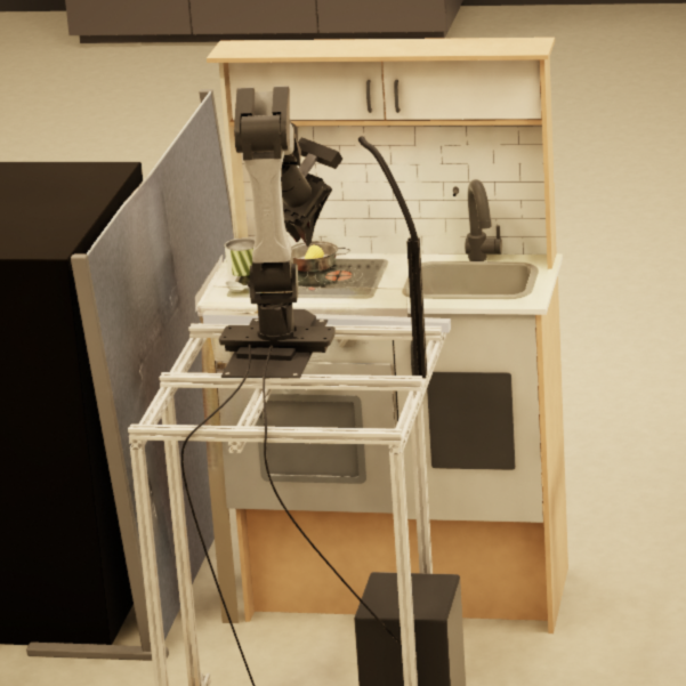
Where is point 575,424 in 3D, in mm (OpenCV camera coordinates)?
(526, 183, 6067)

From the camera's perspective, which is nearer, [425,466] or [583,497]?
[425,466]

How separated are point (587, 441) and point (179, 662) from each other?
124.2 cm

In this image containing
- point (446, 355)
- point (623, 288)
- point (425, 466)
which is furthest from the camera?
point (623, 288)

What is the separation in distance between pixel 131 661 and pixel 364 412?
672 mm

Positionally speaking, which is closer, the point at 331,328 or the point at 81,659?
the point at 331,328

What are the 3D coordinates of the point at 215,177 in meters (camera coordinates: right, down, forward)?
(-0.276, -0.357, 5.800)

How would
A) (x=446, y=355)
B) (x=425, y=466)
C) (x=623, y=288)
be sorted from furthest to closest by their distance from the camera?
(x=623, y=288) → (x=446, y=355) → (x=425, y=466)

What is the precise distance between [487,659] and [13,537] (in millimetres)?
943

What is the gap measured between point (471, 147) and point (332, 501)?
2.385 feet

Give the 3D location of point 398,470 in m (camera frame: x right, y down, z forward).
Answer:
(0.092, 0.210, 4.412)

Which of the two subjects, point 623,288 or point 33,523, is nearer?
point 33,523

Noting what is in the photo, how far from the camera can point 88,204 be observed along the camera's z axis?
520.1cm

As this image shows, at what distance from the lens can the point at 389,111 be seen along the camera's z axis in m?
5.04

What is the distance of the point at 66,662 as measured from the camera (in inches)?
204.79

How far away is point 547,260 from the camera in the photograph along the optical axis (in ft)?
16.70

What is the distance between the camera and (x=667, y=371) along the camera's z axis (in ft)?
20.68

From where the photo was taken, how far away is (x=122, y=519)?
16.663 ft

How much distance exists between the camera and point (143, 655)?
17.002ft

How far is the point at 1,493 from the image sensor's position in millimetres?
5149

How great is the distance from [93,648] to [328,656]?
1.507 feet

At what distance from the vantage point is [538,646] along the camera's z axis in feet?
16.87

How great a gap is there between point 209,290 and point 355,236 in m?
0.32
